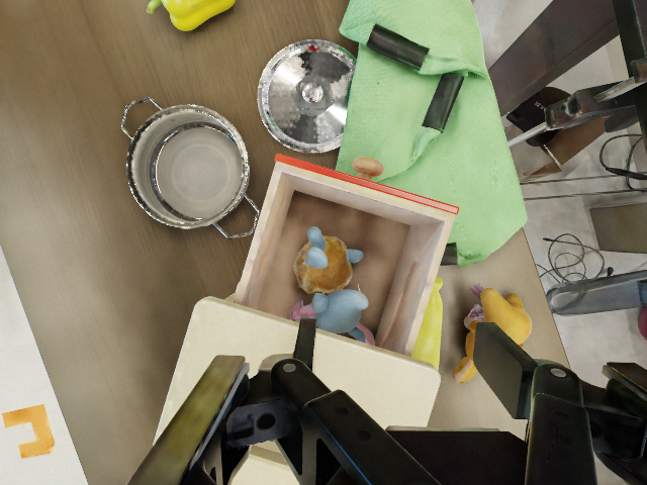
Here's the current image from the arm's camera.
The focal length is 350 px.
> What's the camera depth reading for the silver pot at pixel [203, 149]?
1) 30.7 centimetres 2) 16.5 centimetres
1
> At what distance from the camera does the plush toy at pixel [335, 269] appear?
1) 25.9 centimetres 2) 44.9 centimetres
1
> Check whether the point at [378, 394] lies at a greater depth than the point at [559, 189].
1) No 2) Yes
1
